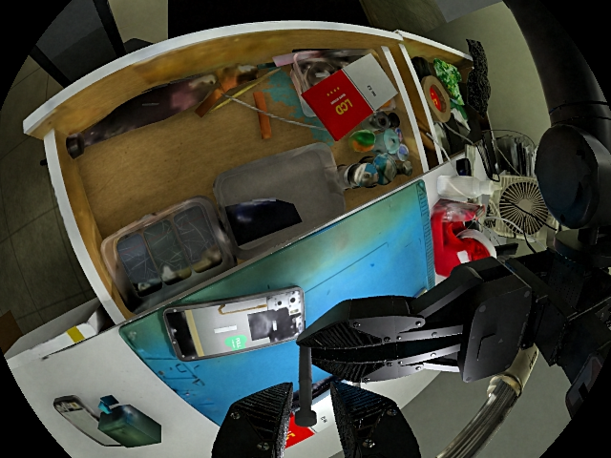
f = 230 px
[INFO] depth to the white bottle @ [464, 188]: 30.1 centimeters
[INFO] larger camera distance the open silver smartphone @ [277, 315] or the point at [315, 343]: The open silver smartphone @ [277, 315]
[INFO] distance camera to the red tape dispenser @ [452, 235]: 32.4 centimeters
[INFO] the grey screwdriver @ [307, 416]-to-point at [260, 172] depth gap: 21.0 centimeters
[INFO] range the open silver smartphone @ [277, 315] to the white bottle @ [464, 188]: 33.8 centimeters
[INFO] camera distance the point at [476, 216] minus the point at [91, 214]: 7.3 centimeters
